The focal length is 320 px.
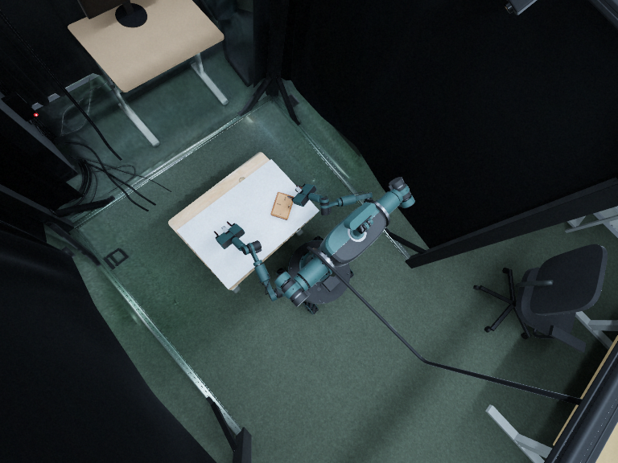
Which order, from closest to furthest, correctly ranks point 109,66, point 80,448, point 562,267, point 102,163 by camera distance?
point 80,448 < point 109,66 < point 562,267 < point 102,163

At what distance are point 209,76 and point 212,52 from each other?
275 mm

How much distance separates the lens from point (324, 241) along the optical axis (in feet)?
4.82

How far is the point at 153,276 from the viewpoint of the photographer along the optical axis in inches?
98.22

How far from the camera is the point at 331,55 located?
2.28m

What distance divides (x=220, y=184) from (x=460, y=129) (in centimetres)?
152.1

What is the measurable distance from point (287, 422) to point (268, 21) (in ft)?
9.84

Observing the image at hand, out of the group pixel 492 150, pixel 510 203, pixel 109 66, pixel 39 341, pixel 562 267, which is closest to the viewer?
pixel 39 341

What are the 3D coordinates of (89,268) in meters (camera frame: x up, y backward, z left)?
(-0.283, -2.431, 1.660)

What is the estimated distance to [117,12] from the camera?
2159mm

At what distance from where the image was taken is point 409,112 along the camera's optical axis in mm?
2092

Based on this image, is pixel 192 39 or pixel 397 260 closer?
pixel 192 39

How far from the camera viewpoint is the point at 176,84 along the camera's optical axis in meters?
2.95

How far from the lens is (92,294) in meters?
2.39

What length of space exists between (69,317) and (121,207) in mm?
1073

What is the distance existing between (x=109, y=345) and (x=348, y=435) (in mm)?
1813

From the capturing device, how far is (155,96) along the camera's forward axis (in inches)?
113.50

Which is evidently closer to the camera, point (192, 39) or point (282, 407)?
point (192, 39)

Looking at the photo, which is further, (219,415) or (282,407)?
(282,407)

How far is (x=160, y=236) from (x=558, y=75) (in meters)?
2.63

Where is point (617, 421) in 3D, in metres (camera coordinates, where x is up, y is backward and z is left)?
(-0.361, -0.609, -0.585)

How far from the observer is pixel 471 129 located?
1758 millimetres

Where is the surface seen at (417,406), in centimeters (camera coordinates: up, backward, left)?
(-140.7, -258.3, -87.0)
